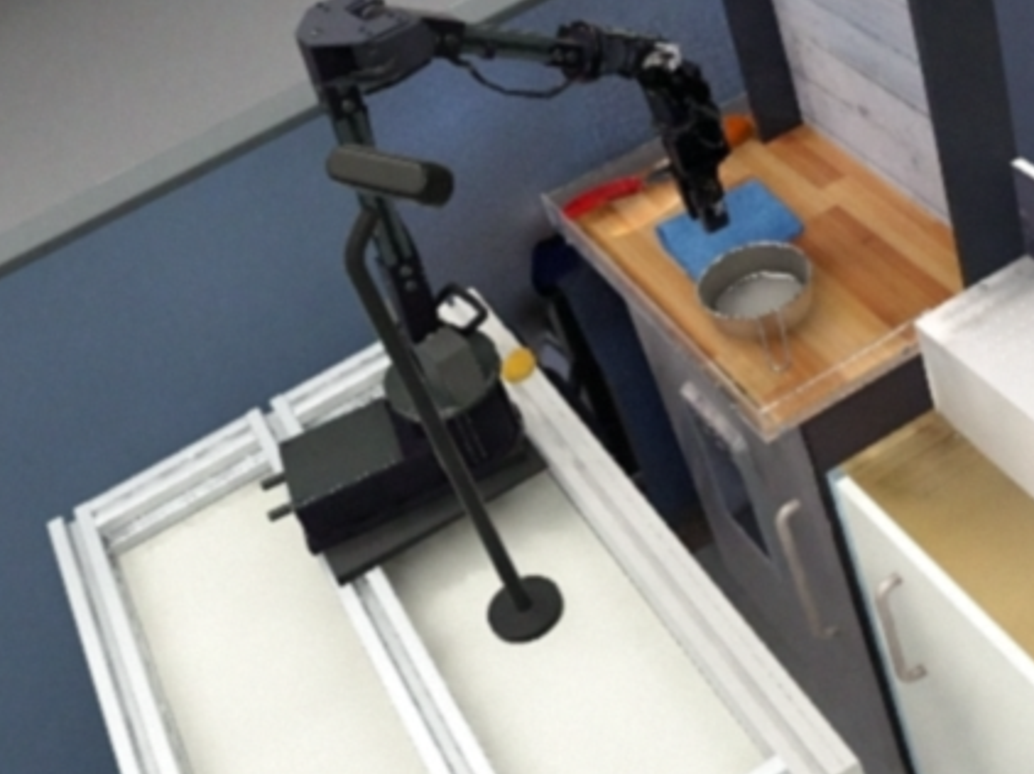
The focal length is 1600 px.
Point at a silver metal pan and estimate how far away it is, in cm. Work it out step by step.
Position in the image: (748, 275)
Opposite edges: (698, 280), (805, 315)
Span in the image = √((805 − 698)² + (315 − 280)²) = 113 px
Physical span ≈ 10.1 cm
Depth = focal length × physical span ÷ span in the image = 1600 × 10.1 ÷ 113 = 143.0 cm
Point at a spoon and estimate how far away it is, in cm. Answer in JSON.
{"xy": [594, 199], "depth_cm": 154.7}
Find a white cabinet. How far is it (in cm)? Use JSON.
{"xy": [969, 701], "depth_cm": 127.5}
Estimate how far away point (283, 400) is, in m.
1.467
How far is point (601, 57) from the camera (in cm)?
123.3
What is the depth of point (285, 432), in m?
1.448
